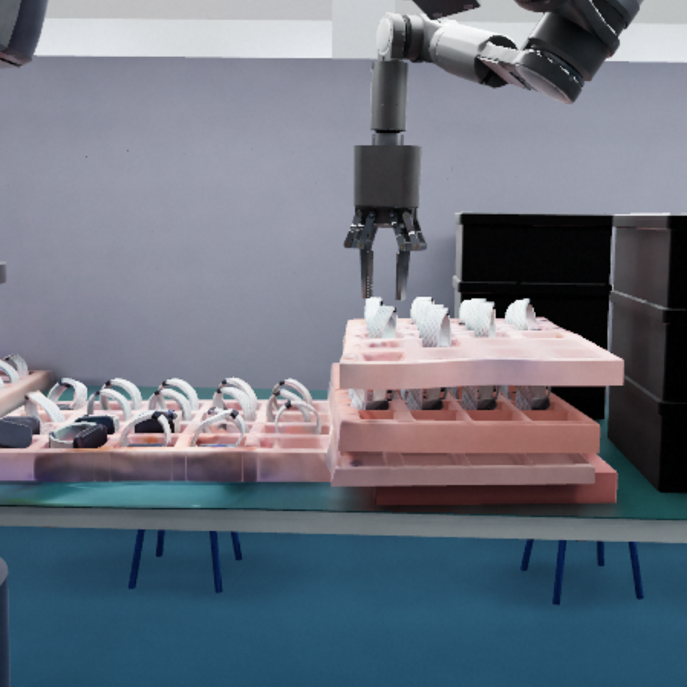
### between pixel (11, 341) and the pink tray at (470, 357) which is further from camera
pixel (11, 341)

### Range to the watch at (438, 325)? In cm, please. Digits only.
112.8

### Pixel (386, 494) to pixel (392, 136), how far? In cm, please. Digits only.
46.0

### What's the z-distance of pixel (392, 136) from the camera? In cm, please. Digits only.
119.3

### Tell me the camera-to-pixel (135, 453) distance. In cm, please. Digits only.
115.3

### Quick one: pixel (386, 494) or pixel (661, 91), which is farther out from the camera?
pixel (661, 91)

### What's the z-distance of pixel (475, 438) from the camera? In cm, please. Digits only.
102.7

